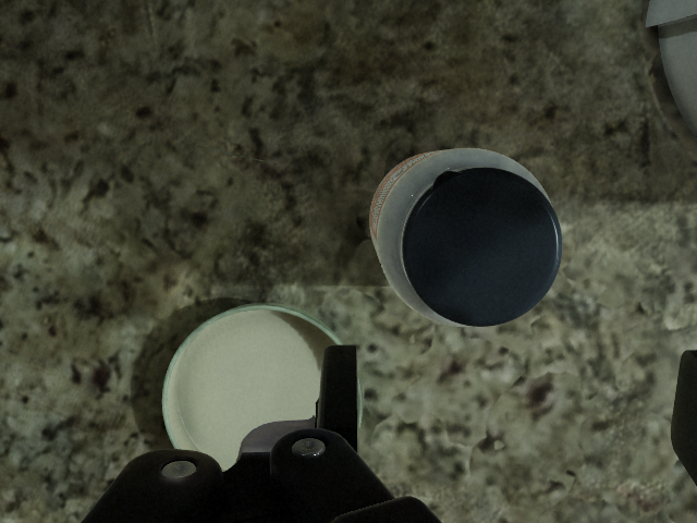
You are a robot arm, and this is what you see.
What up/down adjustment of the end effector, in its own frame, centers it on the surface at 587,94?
0.04 m up
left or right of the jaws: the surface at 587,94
Right
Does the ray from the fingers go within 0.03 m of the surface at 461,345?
Nope
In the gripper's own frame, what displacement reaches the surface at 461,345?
0.01 m right, then 0.05 m down, then 0.13 m forward
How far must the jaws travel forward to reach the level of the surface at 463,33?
0.16 m
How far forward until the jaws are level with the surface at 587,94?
0.15 m
